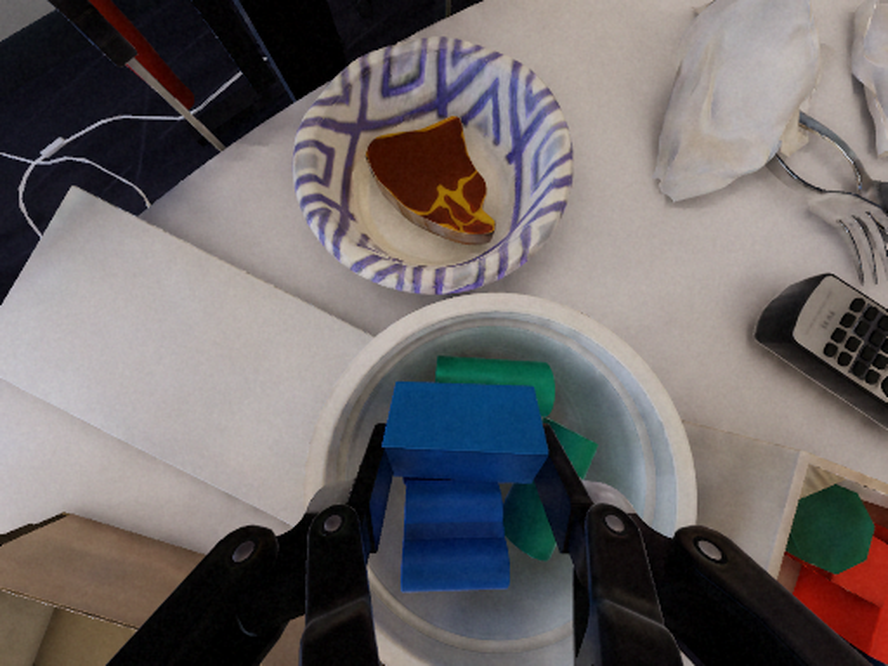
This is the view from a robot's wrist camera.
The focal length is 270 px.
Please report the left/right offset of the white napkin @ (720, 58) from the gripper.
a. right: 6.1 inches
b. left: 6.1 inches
a.
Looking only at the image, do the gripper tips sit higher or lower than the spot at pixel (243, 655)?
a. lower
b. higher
b.
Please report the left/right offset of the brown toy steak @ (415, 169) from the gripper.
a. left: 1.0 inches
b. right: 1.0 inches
a.
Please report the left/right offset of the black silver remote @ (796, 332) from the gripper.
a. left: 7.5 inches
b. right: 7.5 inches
b.
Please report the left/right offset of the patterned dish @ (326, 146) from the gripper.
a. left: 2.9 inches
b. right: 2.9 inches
a.
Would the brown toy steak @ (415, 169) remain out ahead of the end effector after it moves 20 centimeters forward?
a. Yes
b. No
b.
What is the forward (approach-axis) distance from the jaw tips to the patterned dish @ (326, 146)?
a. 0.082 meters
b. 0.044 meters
a.
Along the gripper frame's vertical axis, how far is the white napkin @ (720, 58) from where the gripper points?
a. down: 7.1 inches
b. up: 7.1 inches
b.
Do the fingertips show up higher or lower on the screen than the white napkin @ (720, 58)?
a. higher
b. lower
b.
